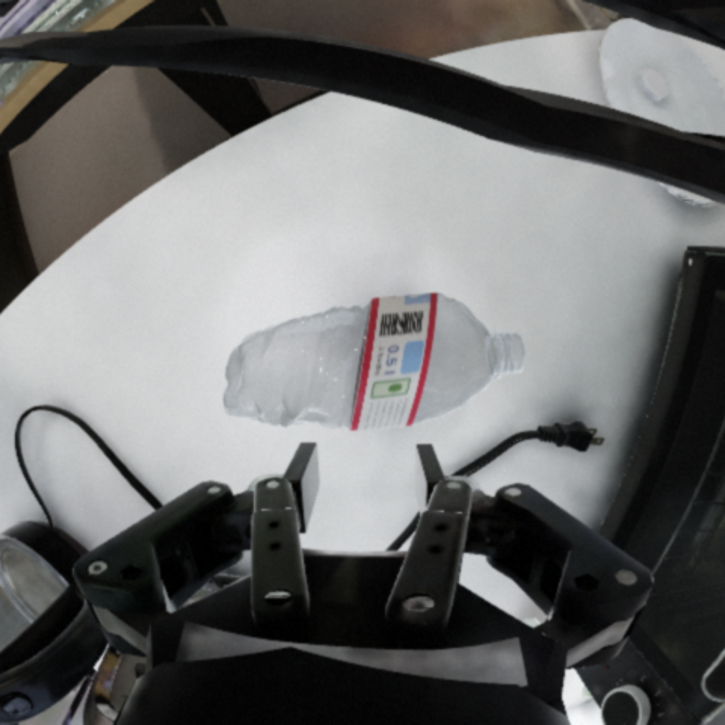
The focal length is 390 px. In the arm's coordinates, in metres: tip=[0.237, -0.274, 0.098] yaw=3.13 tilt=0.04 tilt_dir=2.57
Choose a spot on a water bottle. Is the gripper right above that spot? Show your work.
Water bottle: at (325, 367)
Going straight down, the gripper lands at: (366, 417)
Error right in the picture ~ -0.021 m
Error up in the picture ~ 0.030 m
Picture right, in the arm's axes = (cos(yaw), sin(yaw)) = (cos(3.13), sin(3.13)) = (-1.000, 0.012)
Picture up, in the arm's axes = (-sin(yaw), cos(yaw)) = (-0.012, -1.000)
Move = error right * picture right + error up * picture up = -0.021 * (-1.000, 0.012) + 0.030 * (-0.012, -1.000) = (0.021, -0.030) m
Goal = tip + move = (0.237, -0.274) + (0.021, -0.030) = (0.258, -0.304) m
Distance to move = sqrt(0.021**2 + (-0.030)**2) = 0.037 m
Lined up (within 0.02 m)? 0.037 >= 0.02, so no
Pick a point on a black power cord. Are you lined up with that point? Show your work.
Black power cord: at (558, 432)
Going straight down, the gripper lands at: (366, 417)
Error right in the picture ~ 0.135 m
Error up in the picture ~ -0.025 m
Picture right, in the arm's axes = (cos(yaw), sin(yaw)) = (cos(3.13), sin(3.13)) = (-1.000, 0.012)
Picture up, in the arm's axes = (-sin(yaw), cos(yaw)) = (-0.012, -1.000)
Move = error right * picture right + error up * picture up = 0.135 * (-1.000, 0.012) + (-0.025) * (-0.012, -1.000) = (-0.135, 0.027) m
Goal = tip + move = (0.237, -0.274) + (-0.135, 0.027) = (0.102, -0.247) m
Distance to move = sqrt((-0.135)**2 + 0.027**2) = 0.138 m
Lined up (within 0.02 m)? 0.138 >= 0.02, so no
